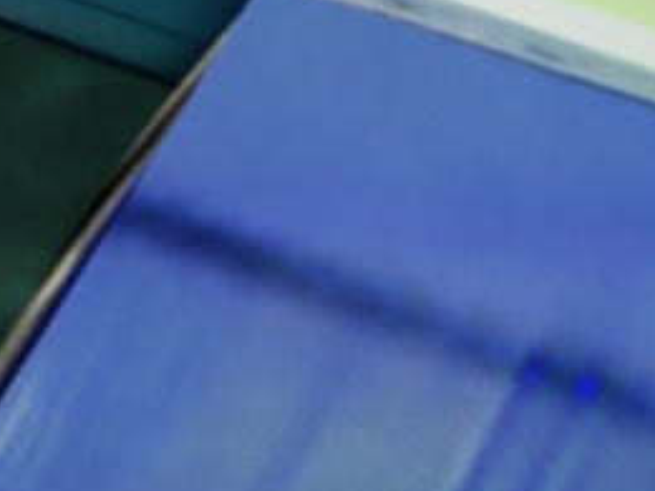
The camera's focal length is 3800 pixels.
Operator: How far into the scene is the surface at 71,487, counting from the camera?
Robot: I'd say 2.16 m.
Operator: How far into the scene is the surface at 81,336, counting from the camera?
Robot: I'd say 2.24 m.
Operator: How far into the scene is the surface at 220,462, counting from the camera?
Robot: I'd say 2.18 m.
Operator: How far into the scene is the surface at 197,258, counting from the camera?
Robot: I'd say 2.28 m.
